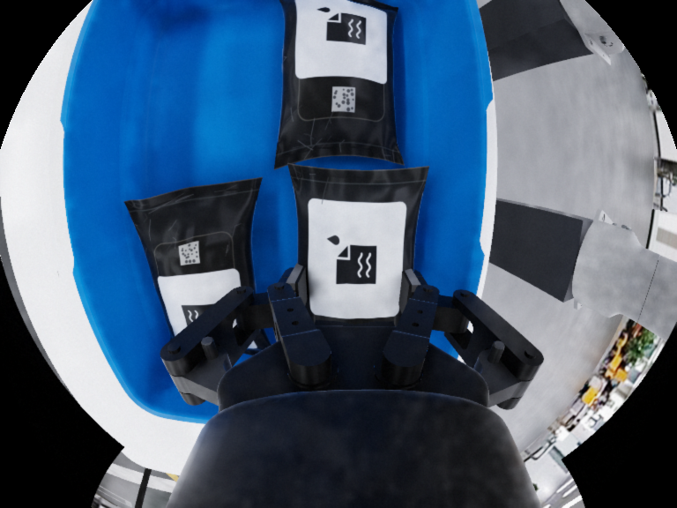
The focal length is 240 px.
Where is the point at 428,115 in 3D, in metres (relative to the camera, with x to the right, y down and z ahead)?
(0.059, -0.090, 0.134)

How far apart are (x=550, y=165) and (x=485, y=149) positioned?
6.235ft

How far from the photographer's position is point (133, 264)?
0.425ft

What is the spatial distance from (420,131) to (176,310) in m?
0.202

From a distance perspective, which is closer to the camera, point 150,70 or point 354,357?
point 354,357

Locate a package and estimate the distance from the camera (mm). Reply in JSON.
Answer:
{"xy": [334, 99], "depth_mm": 119}

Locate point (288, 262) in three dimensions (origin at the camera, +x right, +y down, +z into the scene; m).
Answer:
(-0.036, 0.006, 0.173)

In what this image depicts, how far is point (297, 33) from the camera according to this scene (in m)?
0.102

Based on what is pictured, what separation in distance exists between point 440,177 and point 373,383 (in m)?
0.123

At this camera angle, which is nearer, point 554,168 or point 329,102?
point 329,102

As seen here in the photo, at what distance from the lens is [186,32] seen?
104mm

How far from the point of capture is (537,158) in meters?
1.152

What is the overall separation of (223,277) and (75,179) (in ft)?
0.369

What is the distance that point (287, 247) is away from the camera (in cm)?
17.0

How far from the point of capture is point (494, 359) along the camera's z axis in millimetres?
70

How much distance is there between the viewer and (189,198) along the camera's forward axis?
128 millimetres

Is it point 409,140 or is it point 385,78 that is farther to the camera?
point 409,140

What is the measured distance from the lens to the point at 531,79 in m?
0.975
